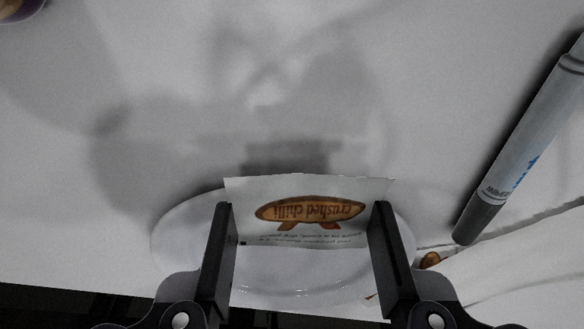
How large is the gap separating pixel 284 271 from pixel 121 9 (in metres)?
0.21

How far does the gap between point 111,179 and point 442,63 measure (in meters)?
0.17

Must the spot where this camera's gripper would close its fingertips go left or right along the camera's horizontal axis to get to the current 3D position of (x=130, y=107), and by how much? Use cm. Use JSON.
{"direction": "left", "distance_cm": 7.6}

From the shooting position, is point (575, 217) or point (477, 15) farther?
point (575, 217)

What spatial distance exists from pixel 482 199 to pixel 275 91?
0.13 metres

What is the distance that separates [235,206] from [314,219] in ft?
0.11

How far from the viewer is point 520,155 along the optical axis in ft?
0.43

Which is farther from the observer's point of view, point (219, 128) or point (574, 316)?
point (574, 316)

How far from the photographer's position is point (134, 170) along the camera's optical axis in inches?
6.21

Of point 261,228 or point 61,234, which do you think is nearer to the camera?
point 261,228

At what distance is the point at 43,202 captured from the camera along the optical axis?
17.8cm

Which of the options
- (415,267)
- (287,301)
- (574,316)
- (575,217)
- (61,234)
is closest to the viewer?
(575,217)

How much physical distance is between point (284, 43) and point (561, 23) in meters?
0.10

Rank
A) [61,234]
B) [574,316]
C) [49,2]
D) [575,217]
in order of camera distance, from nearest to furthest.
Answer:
[49,2] < [575,217] < [61,234] < [574,316]

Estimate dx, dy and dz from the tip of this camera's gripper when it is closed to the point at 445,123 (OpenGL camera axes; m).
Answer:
(0.067, 0.037, -0.012)

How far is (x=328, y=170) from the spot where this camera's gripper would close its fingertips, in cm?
4.1

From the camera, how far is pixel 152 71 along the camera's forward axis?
0.12 meters

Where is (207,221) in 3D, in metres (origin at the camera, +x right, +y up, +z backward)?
(-0.053, -0.036, -0.180)

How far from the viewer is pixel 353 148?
5.73 inches

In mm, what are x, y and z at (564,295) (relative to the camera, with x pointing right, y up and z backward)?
(267, -128, -284)

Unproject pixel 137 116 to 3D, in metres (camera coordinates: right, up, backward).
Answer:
(-0.071, 0.022, -0.132)

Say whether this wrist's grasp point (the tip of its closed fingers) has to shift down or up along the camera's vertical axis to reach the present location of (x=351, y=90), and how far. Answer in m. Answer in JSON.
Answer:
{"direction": "up", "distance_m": 0.049}

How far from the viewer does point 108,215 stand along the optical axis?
187 millimetres

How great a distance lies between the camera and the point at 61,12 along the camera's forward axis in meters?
0.10

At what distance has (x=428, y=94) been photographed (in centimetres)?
12.3

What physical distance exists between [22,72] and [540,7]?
0.20 m

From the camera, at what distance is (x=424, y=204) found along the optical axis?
17.9 cm
